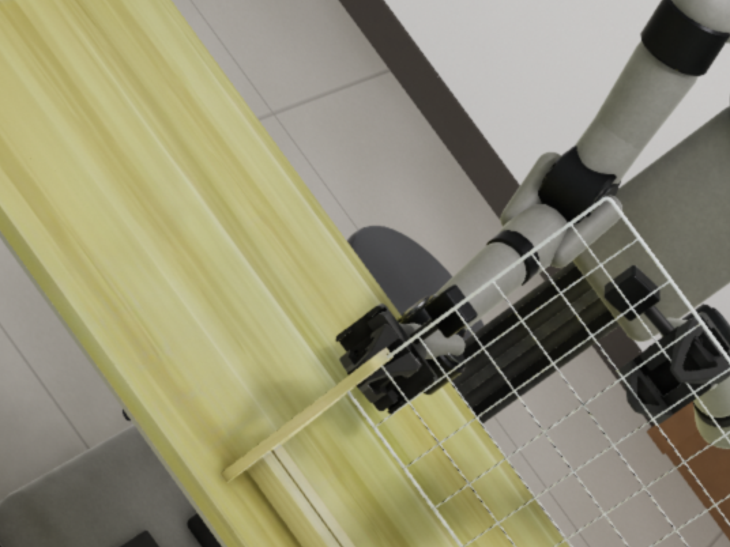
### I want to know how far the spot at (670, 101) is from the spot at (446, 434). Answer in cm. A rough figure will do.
Roughly 47 cm.

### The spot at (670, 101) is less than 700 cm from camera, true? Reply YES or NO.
YES

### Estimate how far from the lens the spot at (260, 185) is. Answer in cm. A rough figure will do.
Approximately 303 cm.

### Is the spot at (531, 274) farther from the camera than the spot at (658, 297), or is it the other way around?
The farther one is the spot at (531, 274).

